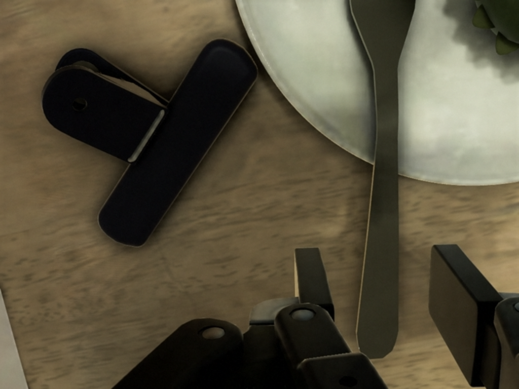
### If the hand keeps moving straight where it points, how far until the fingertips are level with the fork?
5.3cm.

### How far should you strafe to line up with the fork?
Right by 0.8cm.

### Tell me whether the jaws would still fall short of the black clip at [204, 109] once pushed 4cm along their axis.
Yes.

